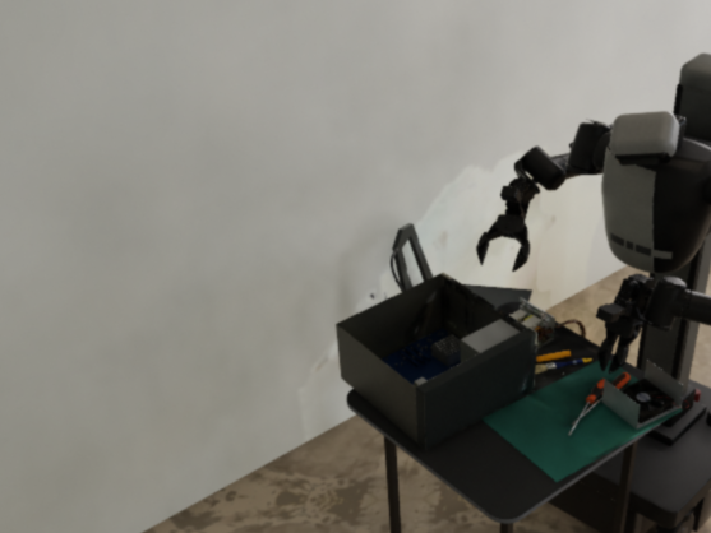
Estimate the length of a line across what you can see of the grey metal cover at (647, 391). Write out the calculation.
True span ≈ 18.7 cm
Edge pixels: (611, 409), (675, 378)
Span in the image = sqrt((675 - 611)^2 + (409 - 378)^2) = 71 px
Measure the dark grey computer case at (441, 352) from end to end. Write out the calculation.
True span ≈ 47.7 cm
Edge pixels: (363, 396), (509, 315)
Span in the image = sqrt((509 - 363)^2 + (396 - 315)^2) = 167 px
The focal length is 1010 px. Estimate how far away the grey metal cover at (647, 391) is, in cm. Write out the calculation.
Depth = focal length * true span / span in the image = 1010 * 18.7 / 71 = 266.0 cm
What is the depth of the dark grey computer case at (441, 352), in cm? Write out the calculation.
Depth = focal length * true span / span in the image = 1010 * 47.7 / 167 = 288.5 cm
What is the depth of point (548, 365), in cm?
300.7
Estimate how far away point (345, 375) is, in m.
3.047
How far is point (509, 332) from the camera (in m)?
2.849
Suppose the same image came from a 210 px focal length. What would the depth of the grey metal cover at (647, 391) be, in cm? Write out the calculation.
Depth = focal length * true span / span in the image = 210 * 18.7 / 71 = 55.3 cm
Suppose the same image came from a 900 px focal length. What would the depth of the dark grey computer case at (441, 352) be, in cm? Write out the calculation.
Depth = focal length * true span / span in the image = 900 * 47.7 / 167 = 257.1 cm
